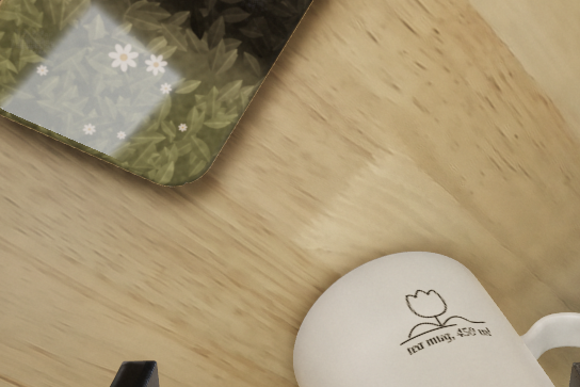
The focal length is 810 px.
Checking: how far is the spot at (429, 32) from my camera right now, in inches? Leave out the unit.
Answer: 10.7
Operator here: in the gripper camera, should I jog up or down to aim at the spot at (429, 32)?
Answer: up
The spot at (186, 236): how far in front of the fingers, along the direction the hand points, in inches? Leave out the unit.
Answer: 4.0
